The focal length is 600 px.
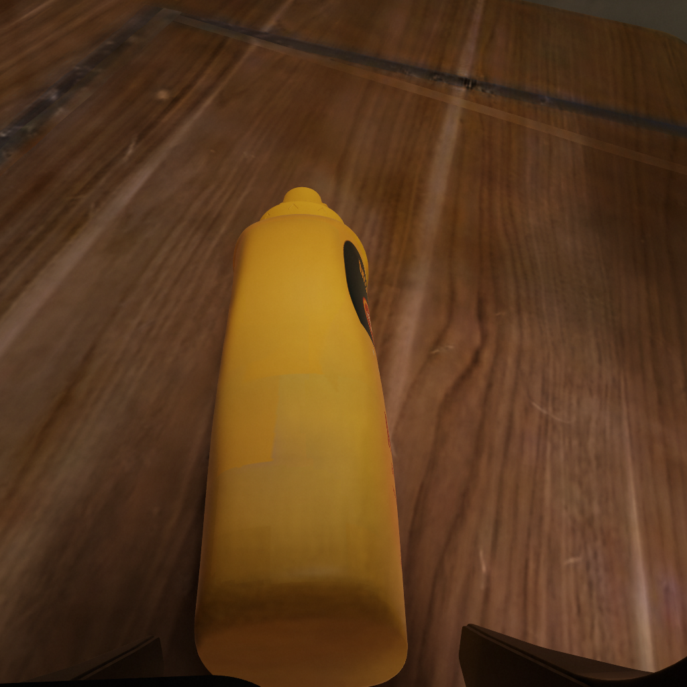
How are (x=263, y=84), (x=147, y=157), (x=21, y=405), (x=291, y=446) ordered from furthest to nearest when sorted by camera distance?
1. (x=263, y=84)
2. (x=147, y=157)
3. (x=21, y=405)
4. (x=291, y=446)

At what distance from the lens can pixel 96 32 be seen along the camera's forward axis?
18.59 inches

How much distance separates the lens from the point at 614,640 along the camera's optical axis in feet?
0.708

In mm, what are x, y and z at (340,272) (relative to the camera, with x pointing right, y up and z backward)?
(-1, 23, -192)

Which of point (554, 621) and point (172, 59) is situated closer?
point (554, 621)

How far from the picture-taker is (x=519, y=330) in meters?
0.313

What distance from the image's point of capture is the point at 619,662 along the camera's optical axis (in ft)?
0.693

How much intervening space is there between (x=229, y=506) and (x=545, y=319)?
0.234 m

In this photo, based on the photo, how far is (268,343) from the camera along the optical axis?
6.95 inches

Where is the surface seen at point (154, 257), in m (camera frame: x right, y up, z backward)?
(-0.099, 0.045, -0.315)

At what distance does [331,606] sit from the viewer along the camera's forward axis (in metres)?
0.127

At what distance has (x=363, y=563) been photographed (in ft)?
0.419

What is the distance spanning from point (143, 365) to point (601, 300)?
9.69 inches

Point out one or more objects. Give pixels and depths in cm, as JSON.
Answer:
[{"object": "yellow mustard bottle", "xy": [263, 545], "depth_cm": 12.7}]

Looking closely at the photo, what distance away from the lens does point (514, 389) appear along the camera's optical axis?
0.287 m

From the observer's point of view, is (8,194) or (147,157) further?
(147,157)

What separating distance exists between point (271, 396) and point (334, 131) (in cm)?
30.5

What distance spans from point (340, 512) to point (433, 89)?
1.405 ft
